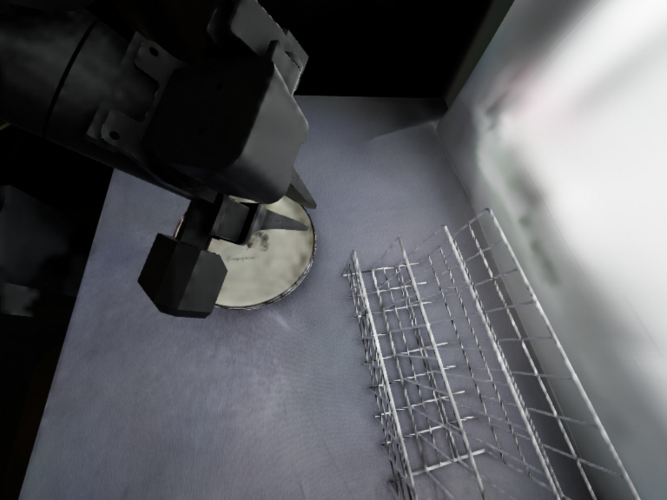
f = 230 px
- Which of these two is further from the camera: the wire dish rack seen at <386, 383>, the spot at <260, 160>?
= wire dish rack seen at <386, 383>
- Which of these two is further from the camera: the spot at <334, 264>, the spot at <62, 27>?
= spot at <334, 264>
- Which of these two is further from the camera: the spot at <453, 494>, the spot at <464, 193>?
= spot at <464, 193>
- Compute the depth of the spot at <57, 368> in camera coordinates. Report lengths in cm. Roughly is fine.
= 26
- The spot at <61, 404> is how far from the camera? Report lengths in cm. Roughly is fine.
= 25
